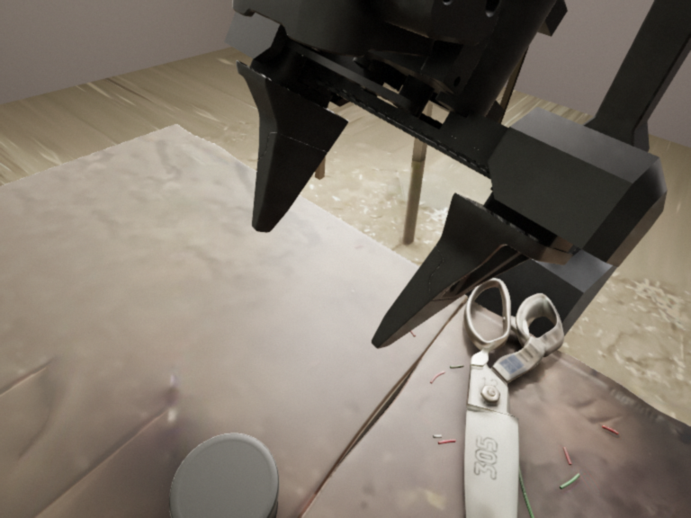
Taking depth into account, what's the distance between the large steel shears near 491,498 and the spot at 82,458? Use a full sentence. In the real scene, the large steel shears near 491,498 and the spot at 82,458 are separated by 294mm, point to point.
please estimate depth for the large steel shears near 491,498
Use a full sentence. Along the camera's viewing axis, the large steel shears near 491,498 is 292mm out.
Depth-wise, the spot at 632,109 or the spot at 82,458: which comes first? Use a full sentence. For the spot at 632,109 versus the spot at 82,458, closer to the camera is the spot at 82,458.
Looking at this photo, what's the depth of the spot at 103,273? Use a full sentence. Relative to the camera, the spot at 103,273 sits at a depth of 414mm.
